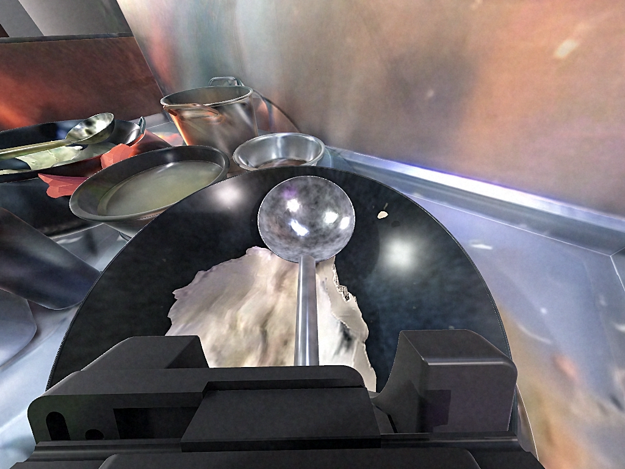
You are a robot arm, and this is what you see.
the long silver metal ladle seen at (311,209) camera distance: 29.1 centimetres
depth of the spot at (223,294): 24.9 centimetres
camera depth of the spot at (298,203): 28.9 centimetres
viewer distance to the spot at (15,300): 27.5 centimetres
measured depth of the spot at (91,279): 31.4 centimetres
